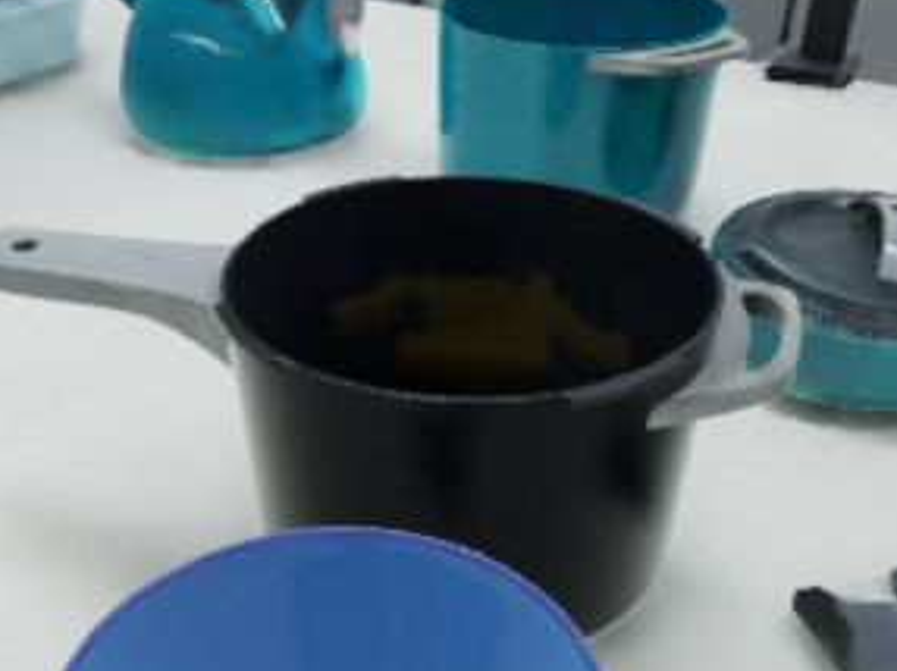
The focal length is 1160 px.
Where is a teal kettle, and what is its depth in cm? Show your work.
Location: (239, 45)
Edges: (122, 44), (360, 29)
Span in the image = √((360 - 122)² + (44 - 29)²) = 238 px
Actual span ≈ 11.1 cm
Distance from the camera = focal length × actual span / span in the image = 1160 × 11.1 / 238 = 54.1 cm
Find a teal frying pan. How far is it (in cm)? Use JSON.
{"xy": [826, 359], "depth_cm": 35.2}
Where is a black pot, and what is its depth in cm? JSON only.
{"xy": [453, 318], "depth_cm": 33.4}
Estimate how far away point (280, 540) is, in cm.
18.9
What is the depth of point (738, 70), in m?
0.65
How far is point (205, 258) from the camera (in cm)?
28.9
